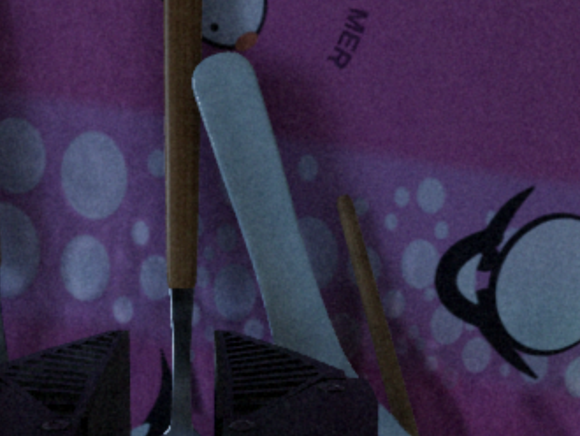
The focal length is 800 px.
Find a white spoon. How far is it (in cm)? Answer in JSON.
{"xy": [225, 90], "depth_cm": 20.4}
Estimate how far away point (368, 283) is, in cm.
22.0
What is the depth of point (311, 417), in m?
0.13
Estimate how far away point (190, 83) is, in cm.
20.6
